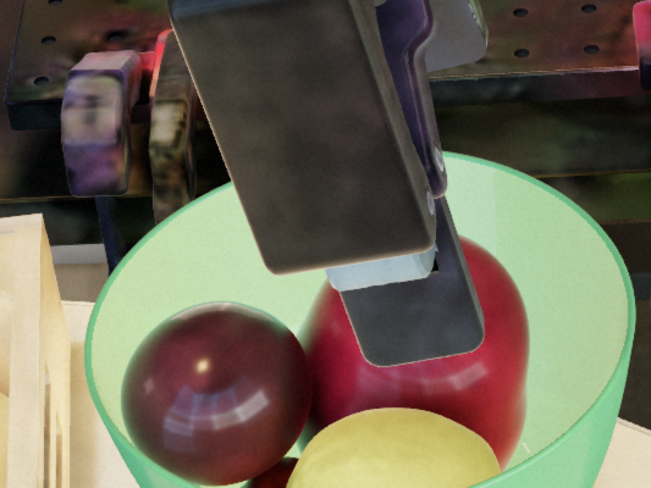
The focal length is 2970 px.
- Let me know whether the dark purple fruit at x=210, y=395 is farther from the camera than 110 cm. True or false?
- false
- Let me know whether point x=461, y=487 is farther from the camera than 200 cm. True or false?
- false
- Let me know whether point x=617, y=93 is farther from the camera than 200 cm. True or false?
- false
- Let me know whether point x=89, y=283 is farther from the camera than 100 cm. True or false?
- true
